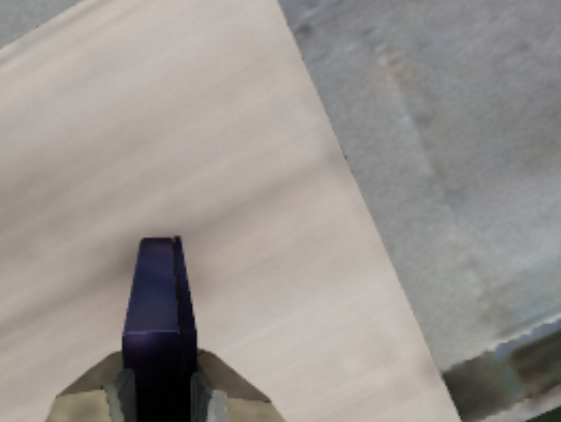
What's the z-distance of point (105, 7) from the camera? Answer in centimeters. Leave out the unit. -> 26.6
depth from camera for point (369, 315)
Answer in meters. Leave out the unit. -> 0.334
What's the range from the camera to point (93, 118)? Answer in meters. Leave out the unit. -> 0.272
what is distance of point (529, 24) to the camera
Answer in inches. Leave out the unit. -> 32.4
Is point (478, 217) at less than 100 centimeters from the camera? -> yes
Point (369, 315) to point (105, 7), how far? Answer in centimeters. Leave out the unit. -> 24.4
